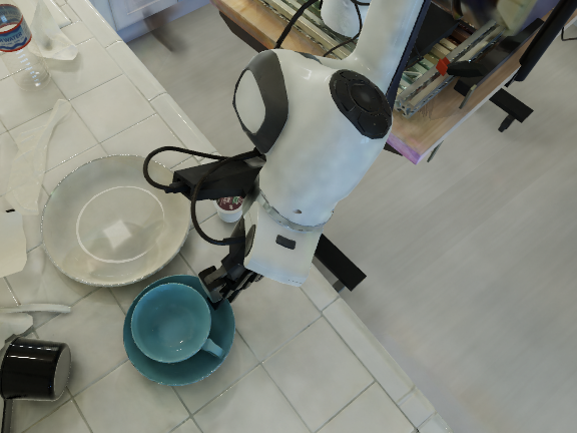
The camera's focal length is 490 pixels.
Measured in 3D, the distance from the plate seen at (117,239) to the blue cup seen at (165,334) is 7 in.
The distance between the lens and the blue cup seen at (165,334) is 26 in.
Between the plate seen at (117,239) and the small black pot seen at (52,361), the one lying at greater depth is the plate.
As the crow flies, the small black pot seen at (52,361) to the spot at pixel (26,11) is 33 in.
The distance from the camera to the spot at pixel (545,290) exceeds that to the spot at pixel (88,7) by 32 in.
